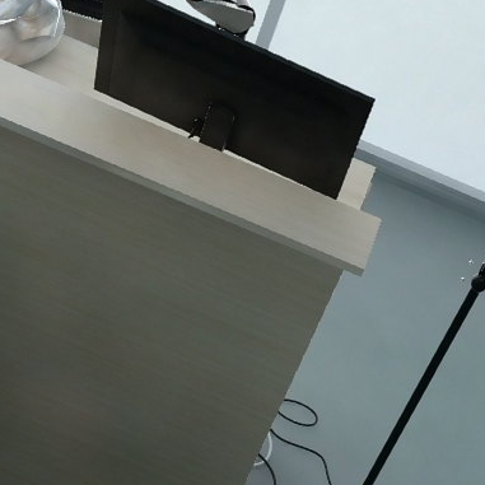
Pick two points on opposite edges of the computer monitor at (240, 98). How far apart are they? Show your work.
True span ≈ 49.8 cm
Endpoints: (100, 35), (355, 151)
Span in pixels = √((355 − 100)² + (151 − 35)²) = 280 px
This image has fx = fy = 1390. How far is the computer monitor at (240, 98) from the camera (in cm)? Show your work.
Depth = focal length × true span ÷ span in pixels = 1390 × 49.8 ÷ 280 = 247.2 cm
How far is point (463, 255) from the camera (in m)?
4.409
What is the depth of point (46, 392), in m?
2.688
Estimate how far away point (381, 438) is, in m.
3.710
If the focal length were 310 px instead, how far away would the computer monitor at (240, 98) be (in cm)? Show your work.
Depth = focal length × true span ÷ span in pixels = 310 × 49.8 ÷ 280 = 55.1 cm
